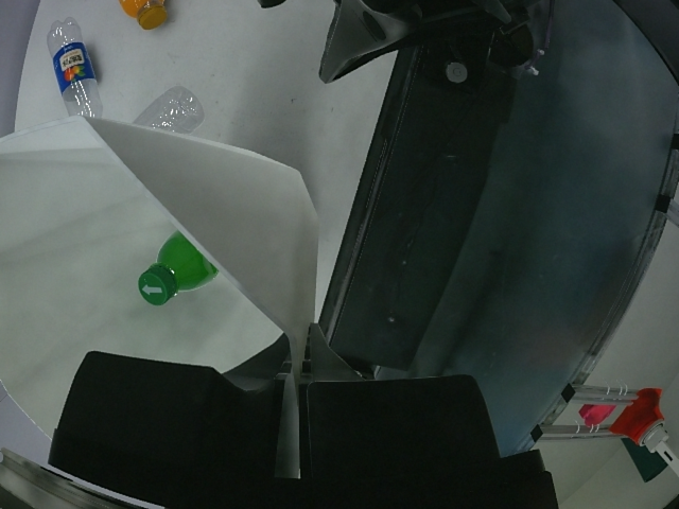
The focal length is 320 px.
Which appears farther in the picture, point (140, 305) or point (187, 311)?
point (187, 311)

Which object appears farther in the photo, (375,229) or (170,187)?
(375,229)

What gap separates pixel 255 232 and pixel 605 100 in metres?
0.523

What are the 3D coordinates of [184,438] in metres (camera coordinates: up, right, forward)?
(-0.019, -0.016, 0.027)

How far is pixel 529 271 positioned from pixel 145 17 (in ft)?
2.102

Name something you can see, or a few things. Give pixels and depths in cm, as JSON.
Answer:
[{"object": "clear plastic bottle", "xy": [77, 92], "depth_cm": 30.8}]

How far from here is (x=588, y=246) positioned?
0.398 metres

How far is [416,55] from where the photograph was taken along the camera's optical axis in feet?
1.109

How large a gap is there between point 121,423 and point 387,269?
0.411m

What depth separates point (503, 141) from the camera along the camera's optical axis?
360mm

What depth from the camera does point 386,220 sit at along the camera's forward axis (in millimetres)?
405

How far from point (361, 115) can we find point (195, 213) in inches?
12.99

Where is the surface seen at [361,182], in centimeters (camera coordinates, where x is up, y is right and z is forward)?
(9.2, 2.8, 40.6)

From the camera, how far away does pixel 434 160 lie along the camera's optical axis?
1.232ft

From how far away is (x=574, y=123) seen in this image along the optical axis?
33.9 cm

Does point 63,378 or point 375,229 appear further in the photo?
point 375,229

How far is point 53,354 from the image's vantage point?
0.162m

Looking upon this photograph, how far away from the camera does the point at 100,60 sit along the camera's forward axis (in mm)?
336
